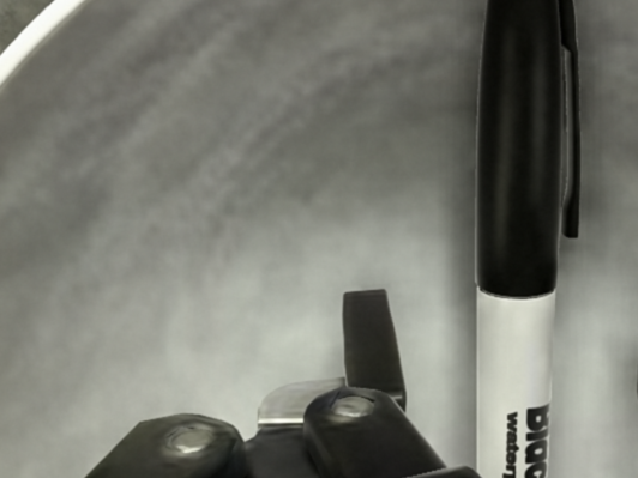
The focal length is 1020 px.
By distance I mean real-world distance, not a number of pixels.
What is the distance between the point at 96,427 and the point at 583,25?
0.339 feet

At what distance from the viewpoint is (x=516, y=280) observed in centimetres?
15.2

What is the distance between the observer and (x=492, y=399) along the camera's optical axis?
6.30 inches

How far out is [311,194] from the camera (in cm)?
17.6

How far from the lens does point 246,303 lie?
182 mm

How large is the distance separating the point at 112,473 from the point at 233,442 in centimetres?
1.4

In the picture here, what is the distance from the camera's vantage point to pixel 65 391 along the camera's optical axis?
0.166 m

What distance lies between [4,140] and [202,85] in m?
0.041

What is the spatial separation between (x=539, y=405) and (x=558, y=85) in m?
0.050

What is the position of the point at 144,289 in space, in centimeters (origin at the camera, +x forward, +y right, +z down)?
(17.3, -2.9, 0.8)

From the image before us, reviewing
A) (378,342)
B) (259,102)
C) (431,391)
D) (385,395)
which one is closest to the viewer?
(385,395)

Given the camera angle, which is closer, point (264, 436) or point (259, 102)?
point (264, 436)

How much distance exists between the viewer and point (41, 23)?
10.2 centimetres

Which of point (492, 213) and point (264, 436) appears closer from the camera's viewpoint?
point (264, 436)

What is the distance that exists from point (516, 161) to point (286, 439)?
5.3cm

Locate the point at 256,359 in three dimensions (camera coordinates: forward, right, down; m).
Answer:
(0.186, -0.011, 0.022)

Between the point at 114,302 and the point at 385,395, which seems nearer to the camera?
the point at 385,395

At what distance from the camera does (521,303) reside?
153 millimetres

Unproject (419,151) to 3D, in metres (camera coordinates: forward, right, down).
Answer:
(0.174, 0.017, -0.015)

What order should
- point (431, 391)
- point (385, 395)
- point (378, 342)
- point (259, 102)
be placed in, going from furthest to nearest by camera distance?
point (431, 391) → point (259, 102) → point (378, 342) → point (385, 395)

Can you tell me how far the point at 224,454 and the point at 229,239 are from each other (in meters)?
0.069

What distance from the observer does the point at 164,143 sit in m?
0.159

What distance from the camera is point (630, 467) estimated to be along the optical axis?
0.194m
